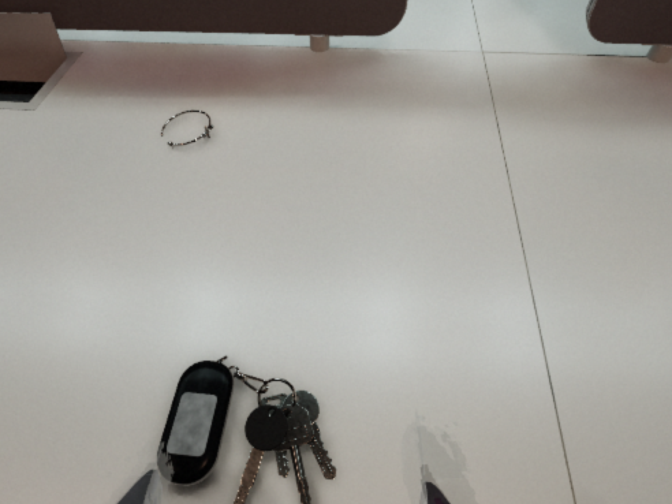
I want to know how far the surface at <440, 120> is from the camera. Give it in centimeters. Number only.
43.8
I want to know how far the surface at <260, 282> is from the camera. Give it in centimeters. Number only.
32.1
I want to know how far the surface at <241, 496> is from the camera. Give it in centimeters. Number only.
23.1
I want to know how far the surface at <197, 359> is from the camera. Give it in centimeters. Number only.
28.3
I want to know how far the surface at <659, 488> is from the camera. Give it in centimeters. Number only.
24.1
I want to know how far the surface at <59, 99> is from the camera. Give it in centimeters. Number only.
46.6
